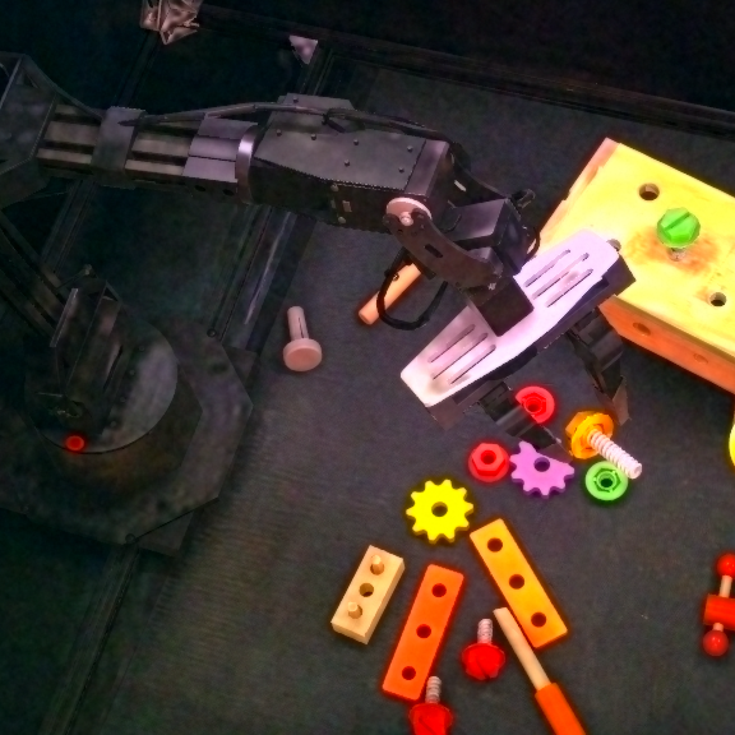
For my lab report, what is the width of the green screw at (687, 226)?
Around 0.1 feet.
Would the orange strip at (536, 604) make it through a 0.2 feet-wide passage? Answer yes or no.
Yes.
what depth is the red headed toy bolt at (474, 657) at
Around 4.4 feet.
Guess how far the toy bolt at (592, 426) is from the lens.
Around 3.7 feet.
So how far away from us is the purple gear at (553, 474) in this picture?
Around 4.7 feet.
